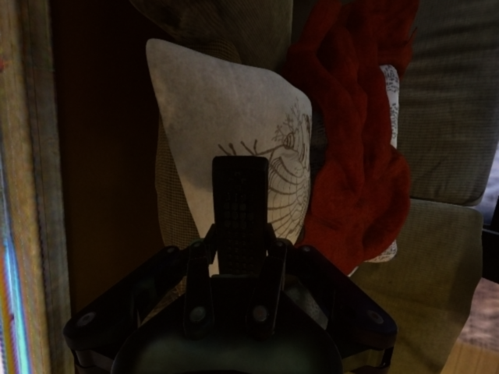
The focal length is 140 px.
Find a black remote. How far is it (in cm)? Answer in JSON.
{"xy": [234, 212], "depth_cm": 13.6}
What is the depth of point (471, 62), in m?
0.421
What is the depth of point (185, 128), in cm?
17.6
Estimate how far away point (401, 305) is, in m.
0.507
